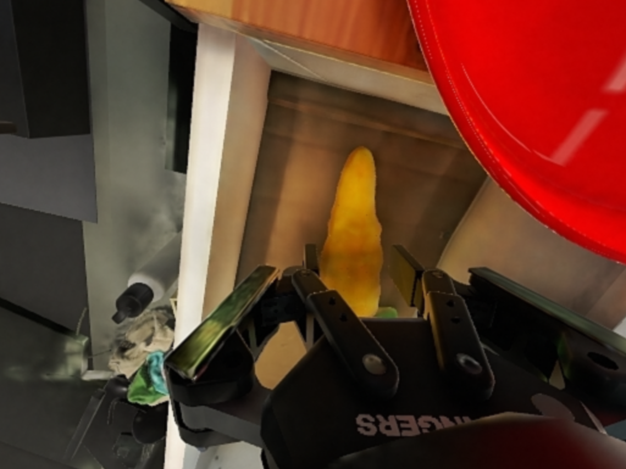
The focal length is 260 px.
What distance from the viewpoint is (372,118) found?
0.142 meters

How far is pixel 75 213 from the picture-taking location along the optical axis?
2.147 feet

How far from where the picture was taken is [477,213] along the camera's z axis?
175 millimetres

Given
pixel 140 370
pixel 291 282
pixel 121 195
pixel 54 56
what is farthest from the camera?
pixel 140 370

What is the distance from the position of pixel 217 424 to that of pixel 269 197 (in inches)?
4.74

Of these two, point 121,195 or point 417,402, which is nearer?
point 417,402

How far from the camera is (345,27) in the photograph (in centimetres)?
5.8

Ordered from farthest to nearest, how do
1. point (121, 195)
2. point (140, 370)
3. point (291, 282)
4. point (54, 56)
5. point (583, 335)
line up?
point (140, 370), point (121, 195), point (54, 56), point (291, 282), point (583, 335)

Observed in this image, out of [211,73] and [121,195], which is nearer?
[211,73]

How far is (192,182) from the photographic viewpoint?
86 mm

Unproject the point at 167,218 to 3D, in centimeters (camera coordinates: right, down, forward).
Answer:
(-40.0, -4.8, 67.1)

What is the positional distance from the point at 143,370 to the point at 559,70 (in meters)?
0.988

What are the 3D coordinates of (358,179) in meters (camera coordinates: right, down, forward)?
(0.024, -0.032, 0.143)

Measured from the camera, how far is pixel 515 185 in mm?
54

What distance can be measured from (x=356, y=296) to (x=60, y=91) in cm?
70.1

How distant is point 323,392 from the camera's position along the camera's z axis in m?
0.071

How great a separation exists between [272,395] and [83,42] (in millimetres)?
776

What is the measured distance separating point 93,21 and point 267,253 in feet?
2.284

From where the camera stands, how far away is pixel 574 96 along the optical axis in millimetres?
62

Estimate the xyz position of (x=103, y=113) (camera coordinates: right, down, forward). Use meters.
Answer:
(-0.499, -0.288, 0.553)

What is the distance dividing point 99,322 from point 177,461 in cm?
91.5

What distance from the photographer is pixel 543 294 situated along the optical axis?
126 mm

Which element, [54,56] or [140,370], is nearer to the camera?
[54,56]
